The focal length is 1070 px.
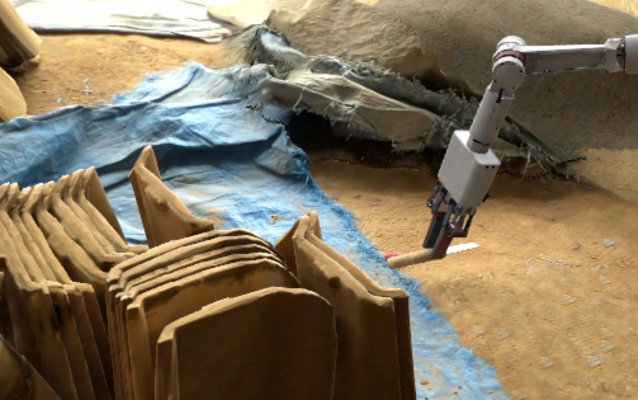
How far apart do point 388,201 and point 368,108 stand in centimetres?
17.1

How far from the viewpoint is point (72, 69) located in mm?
2153

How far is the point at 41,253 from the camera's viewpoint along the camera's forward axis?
1.22m

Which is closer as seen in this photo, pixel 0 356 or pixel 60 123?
pixel 0 356

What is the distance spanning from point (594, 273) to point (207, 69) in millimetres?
905

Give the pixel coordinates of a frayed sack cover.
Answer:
(354, 106)

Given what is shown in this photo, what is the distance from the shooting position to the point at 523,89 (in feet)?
6.62

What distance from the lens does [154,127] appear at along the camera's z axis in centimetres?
194.2

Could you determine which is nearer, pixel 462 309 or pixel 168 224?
pixel 168 224

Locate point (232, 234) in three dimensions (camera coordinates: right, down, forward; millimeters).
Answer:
(-101, 40, 1253)

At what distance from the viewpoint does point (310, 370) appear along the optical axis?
1.23m

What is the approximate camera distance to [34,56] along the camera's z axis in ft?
6.89

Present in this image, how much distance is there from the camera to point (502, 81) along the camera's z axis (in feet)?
4.88

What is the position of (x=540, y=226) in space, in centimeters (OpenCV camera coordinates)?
(38.5, 4.6, 184.8)

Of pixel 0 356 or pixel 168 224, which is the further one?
pixel 168 224

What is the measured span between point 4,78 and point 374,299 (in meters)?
1.10

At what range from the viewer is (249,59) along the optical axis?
84.02 inches

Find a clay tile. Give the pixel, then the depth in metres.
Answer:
(254,351), 1.206 metres

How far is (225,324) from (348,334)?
0.15 m
